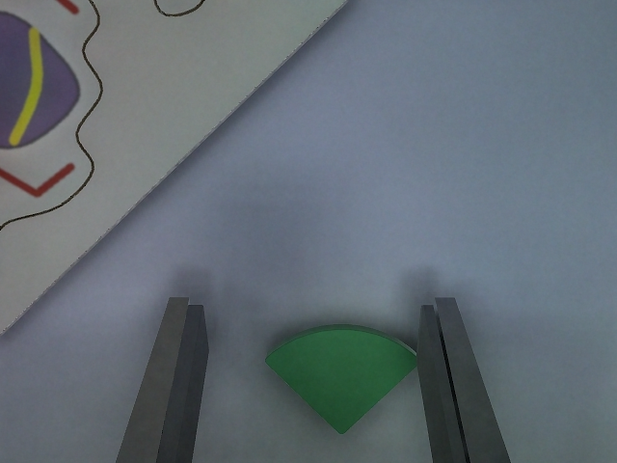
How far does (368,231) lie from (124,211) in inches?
2.14

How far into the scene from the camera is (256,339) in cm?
16.2

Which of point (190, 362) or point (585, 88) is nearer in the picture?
point (190, 362)

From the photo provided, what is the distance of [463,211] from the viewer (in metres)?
0.16

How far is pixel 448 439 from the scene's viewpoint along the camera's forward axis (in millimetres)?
115

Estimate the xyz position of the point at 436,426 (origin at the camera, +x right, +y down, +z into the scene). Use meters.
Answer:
(0.023, 0.036, 0.126)

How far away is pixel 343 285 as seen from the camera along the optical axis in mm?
160

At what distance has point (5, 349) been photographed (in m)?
0.16

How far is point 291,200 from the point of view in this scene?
157 mm

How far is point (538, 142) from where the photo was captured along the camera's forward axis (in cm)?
15.5

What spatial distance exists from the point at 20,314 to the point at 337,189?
7.7 centimetres

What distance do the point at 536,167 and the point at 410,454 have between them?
7.4 centimetres

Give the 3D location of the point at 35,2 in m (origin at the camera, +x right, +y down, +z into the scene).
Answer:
(-0.057, -0.048, 0.145)

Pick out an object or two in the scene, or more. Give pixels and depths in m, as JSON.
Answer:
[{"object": "green curved tile", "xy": [339, 392], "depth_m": 0.158}]

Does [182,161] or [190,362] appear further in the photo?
[182,161]

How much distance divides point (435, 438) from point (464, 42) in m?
0.08

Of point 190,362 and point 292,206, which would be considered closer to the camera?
point 190,362

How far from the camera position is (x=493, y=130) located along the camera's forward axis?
0.507ft
